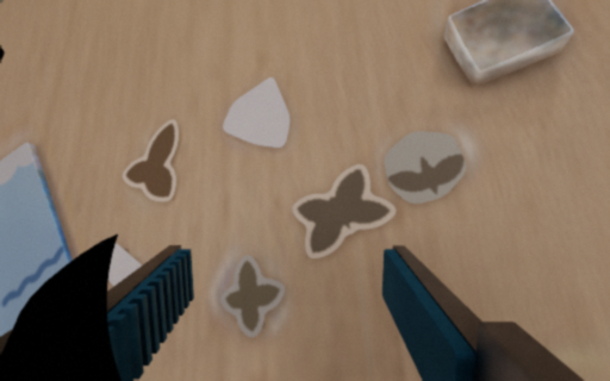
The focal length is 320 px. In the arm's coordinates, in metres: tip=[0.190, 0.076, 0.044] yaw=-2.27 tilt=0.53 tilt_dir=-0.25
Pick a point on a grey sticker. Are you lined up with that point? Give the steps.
Grey sticker: at (429, 166)
Going straight down, the gripper lands at: (342, 281)
Gap right in the picture ≈ 0.063 m
Gap up in the picture ≈ 0.077 m
Picture right, in the arm's axes = (cos(yaw), sin(yaw)) = (cos(-2.27), sin(-2.27)) = (-0.644, -0.765)
Picture up, in the arm's axes = (-sin(yaw), cos(yaw)) = (0.765, -0.644)
Move = gap right · picture right + gap up · picture up = 0.063 · (-0.644, -0.765) + 0.077 · (0.765, -0.644) = (0.018, -0.098) m
New position = tip + move = (0.190, 0.076) + (0.018, -0.098) = (0.208, -0.022) m
Distance to move = √(0.018² + (-0.098)²) = 0.100 m
Lined up (within 0.02 m)? 0.100 ≥ 0.02, so no
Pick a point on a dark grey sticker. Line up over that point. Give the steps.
Dark grey sticker: at (348, 212)
Going straight down, the gripper lands at: (342, 281)
Gap right in the picture ≈ 0.006 m
Gap up in the picture ≈ 0.047 m
Picture right, in the arm's axes = (cos(yaw), sin(yaw)) = (cos(-2.27), sin(-2.27)) = (-0.644, -0.765)
Picture up, in the arm's axes = (-sin(yaw), cos(yaw)) = (0.765, -0.644)
Move = gap right · picture right + gap up · picture up = 0.006 · (-0.644, -0.765) + 0.047 · (0.765, -0.644) = (0.032, -0.035) m
New position = tip + move = (0.190, 0.076) + (0.032, -0.035) = (0.222, 0.041) m
Distance to move = √(0.032² + (-0.035)²) = 0.047 m
Lined up already (within 0.02 m)? 0.047 ≥ 0.02, so no
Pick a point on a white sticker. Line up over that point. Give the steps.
White sticker: at (265, 119)
Going straight down, the gripper lands at: (342, 281)
Gap right in the picture ≈ -0.060 m
Gap up in the picture ≈ 0.129 m
Picture right, in the arm's axes = (cos(yaw), sin(yaw)) = (cos(-2.27), sin(-2.27)) = (-0.644, -0.765)
Picture up, in the arm's axes = (-sin(yaw), cos(yaw)) = (0.765, -0.644)
Move = gap right · picture right + gap up · picture up = -0.060 · (-0.644, -0.765) + 0.129 · (0.765, -0.644) = (0.137, -0.037) m
New position = tip + move = (0.190, 0.076) + (0.137, -0.037) = (0.327, 0.039) m
Distance to move = √(0.137² + (-0.037)²) = 0.142 m
Lined up already (within 0.02 m)? 0.142 ≥ 0.02, so no
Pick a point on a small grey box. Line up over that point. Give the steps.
Small grey box: at (483, 58)
Going straight down, the gripper lands at: (342, 281)
Gap right in the picture ≈ 0.104 m
Gap up in the picture ≈ 0.146 m
Picture right, in the arm's axes = (cos(yaw), sin(yaw)) = (cos(-2.27), sin(-2.27)) = (-0.644, -0.765)
Picture up, in the arm's axes = (-sin(yaw), cos(yaw)) = (0.765, -0.644)
Move = gap right · picture right + gap up · picture up = 0.104 · (-0.644, -0.765) + 0.146 · (0.765, -0.644) = (0.045, -0.174) m
New position = tip + move = (0.190, 0.076) + (0.045, -0.174) = (0.235, -0.098) m
Distance to move = √(0.045² + (-0.174)²) = 0.180 m
Lined up already (within 0.02 m)? 0.180 ≥ 0.02, so no
